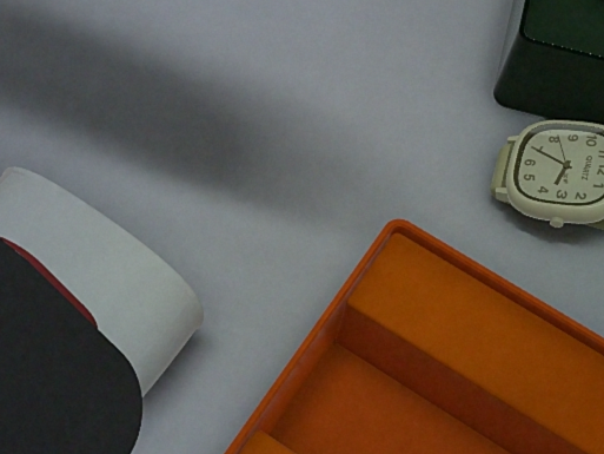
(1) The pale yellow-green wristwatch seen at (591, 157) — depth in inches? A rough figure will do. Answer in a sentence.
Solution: The pale yellow-green wristwatch seen at (591, 157) sits about 15 in away.
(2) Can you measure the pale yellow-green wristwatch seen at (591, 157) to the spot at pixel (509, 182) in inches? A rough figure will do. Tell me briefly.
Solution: Approximately 1 in.
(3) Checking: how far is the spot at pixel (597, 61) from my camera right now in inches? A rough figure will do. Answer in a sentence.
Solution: It's roughly 15 in from the lens.
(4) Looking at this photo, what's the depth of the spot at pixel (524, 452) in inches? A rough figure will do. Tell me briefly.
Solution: Around 13 in.
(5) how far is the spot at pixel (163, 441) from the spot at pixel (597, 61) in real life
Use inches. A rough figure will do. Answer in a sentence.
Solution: It comes to 7 in.
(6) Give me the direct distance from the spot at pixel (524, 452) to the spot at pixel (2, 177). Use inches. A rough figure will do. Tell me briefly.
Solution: Somewhere around 6 in.
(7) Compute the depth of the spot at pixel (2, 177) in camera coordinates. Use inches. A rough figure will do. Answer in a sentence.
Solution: The spot at pixel (2, 177) sits about 13 in away.
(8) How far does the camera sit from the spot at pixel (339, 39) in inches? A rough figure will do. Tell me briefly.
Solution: Close to 16 in.
